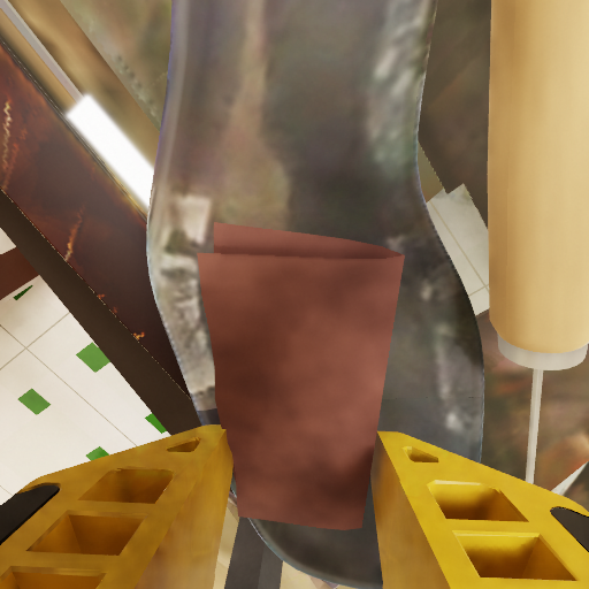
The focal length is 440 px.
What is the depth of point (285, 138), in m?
0.09
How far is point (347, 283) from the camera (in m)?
0.07
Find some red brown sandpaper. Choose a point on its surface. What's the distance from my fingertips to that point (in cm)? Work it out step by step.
Where the fingertips would meet: pixel (299, 445), depth ≈ 9.5 cm
Red brown sandpaper: pixel (288, 407), depth ≈ 8.3 cm
Forward = object depth − fingertip depth = 8.3 − 9.5 = -1.2 cm
Right of the fingertips ≈ -0.2 cm
Down from the fingertips ≈ -1.2 cm
Total distance = √(forward² + right² + down²) = √((-1.2)² + (-0.2)² + (-1.2)²) = 1.7 cm
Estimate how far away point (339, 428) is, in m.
0.08
